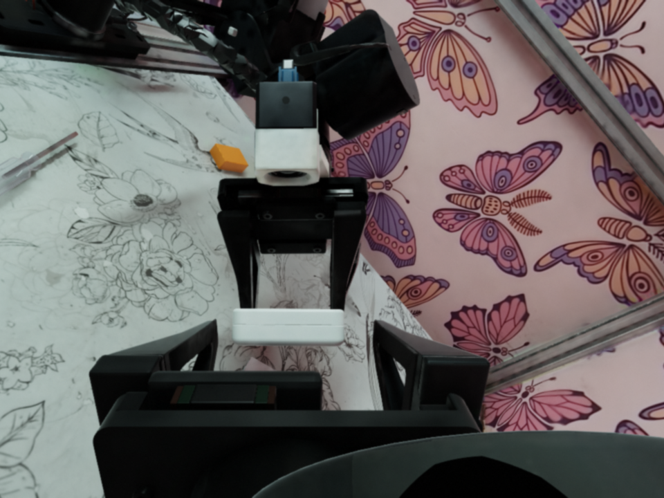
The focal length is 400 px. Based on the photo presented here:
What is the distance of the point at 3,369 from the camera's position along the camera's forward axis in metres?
0.226

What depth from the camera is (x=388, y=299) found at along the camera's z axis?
2.153ft

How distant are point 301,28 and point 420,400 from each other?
29.6cm

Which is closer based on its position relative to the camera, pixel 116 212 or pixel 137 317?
pixel 137 317

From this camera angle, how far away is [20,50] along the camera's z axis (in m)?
0.376

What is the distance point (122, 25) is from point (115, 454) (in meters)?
0.572

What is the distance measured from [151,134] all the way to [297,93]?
13.00 inches

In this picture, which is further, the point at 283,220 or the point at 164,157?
the point at 164,157

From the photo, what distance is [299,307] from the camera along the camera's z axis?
0.472m

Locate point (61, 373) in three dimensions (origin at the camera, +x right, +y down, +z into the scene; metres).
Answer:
(-0.176, 0.081, 0.248)

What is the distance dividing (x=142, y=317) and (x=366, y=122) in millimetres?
233

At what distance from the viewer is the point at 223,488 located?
3.68 inches

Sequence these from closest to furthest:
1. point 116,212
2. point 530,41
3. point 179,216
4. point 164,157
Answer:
point 116,212, point 179,216, point 164,157, point 530,41

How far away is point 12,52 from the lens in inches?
14.49

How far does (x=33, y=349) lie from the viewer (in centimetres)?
24.3

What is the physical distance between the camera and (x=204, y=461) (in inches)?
4.10

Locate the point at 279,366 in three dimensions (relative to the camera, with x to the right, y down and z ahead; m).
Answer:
(-0.053, 0.116, 0.393)

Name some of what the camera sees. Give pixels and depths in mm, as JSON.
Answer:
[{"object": "screwdriver", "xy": [1, 175], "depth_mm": 272}, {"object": "white remote control", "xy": [271, 323], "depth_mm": 175}]
